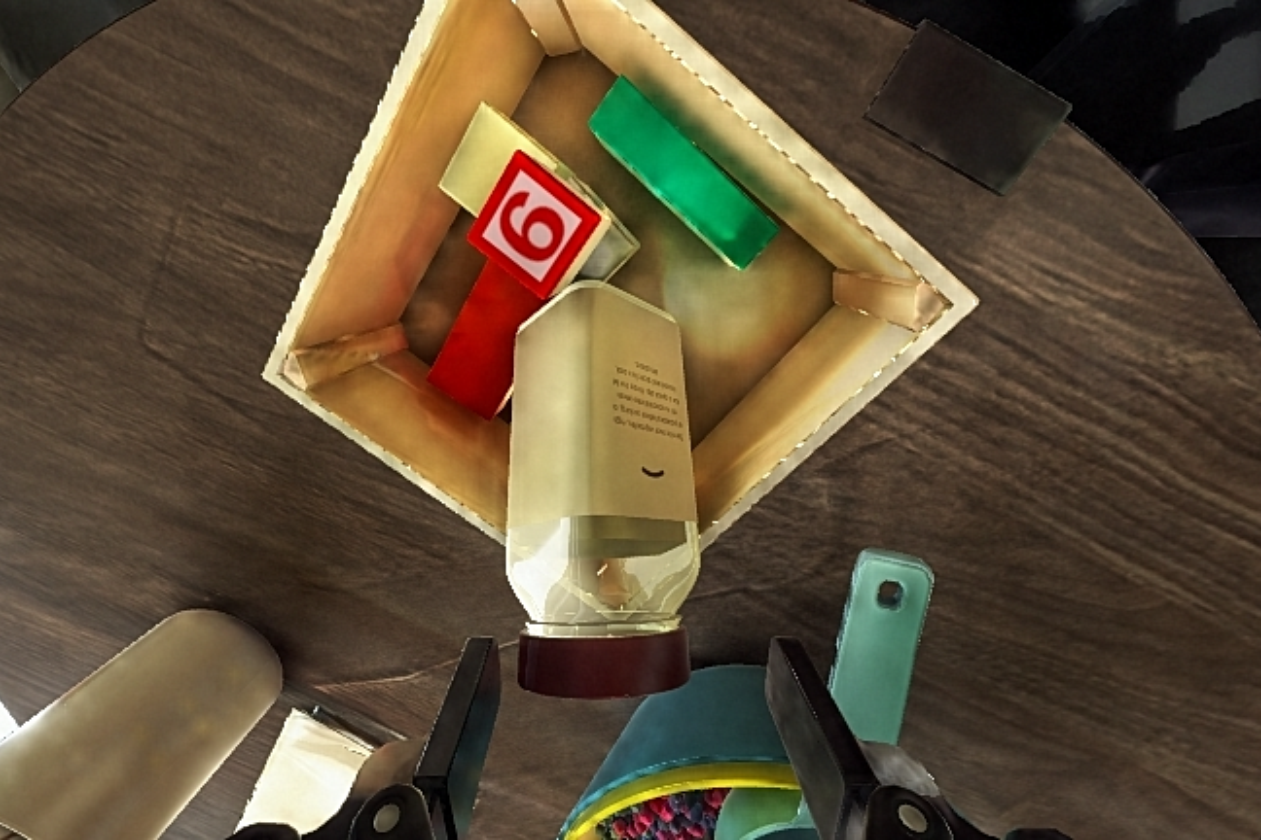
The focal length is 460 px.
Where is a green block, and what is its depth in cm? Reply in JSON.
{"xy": [676, 164], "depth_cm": 12.2}
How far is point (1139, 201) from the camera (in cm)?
14.0
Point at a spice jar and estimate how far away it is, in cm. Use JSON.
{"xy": [573, 432], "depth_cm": 11.3}
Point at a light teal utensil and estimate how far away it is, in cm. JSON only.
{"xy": [892, 627], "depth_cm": 13.4}
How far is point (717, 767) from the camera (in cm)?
15.5
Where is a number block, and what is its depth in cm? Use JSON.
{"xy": [524, 224], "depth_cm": 11.2}
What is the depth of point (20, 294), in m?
0.207
